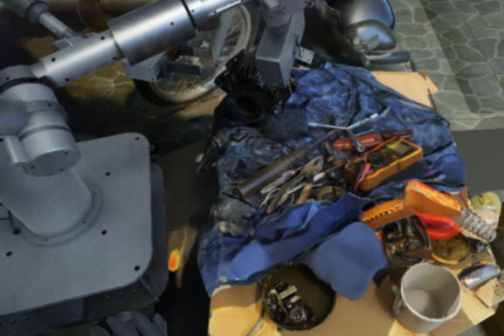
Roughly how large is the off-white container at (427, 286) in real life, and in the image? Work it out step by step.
Physical size ~ 11.1 cm
Edges: (418, 333), (439, 264)
Size in the image = sqrt((439 - 418)**2 + (333 - 264)**2) = 72 px
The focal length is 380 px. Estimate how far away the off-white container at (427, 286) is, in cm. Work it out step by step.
Distance = focal length * physical size / size in the image = 380 * 11.1 / 72 = 58.6 cm
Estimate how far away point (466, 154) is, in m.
1.388
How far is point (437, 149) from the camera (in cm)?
82.6
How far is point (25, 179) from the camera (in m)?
0.771
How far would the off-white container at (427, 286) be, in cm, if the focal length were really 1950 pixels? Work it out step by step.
Distance = focal length * physical size / size in the image = 1950 * 11.1 / 72 = 300.6 cm
